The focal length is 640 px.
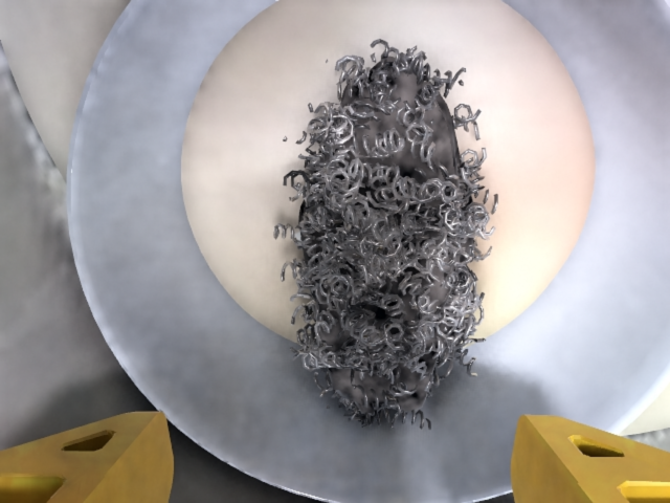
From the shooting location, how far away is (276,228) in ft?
0.534

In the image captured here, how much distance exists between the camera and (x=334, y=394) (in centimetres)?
17.3

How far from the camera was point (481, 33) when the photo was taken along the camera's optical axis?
0.483ft

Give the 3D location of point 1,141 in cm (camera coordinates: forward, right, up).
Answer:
(15.3, -8.0, 2.6)

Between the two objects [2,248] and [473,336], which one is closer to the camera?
[2,248]

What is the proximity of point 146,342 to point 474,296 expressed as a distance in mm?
84

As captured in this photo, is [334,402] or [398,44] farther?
[334,402]

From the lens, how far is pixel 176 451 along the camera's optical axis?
0.525ft

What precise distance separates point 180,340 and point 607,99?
120 mm

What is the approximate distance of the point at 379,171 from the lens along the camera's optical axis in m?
0.148

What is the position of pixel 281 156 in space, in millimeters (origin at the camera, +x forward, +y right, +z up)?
(163, -14, 24)

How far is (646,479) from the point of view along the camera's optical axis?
0.242ft

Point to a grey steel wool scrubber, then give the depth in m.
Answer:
(387, 233), 0.147 m

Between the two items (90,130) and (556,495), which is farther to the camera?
(90,130)

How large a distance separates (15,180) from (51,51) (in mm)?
33

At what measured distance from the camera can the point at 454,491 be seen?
0.156 metres

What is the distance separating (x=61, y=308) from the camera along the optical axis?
0.512 feet
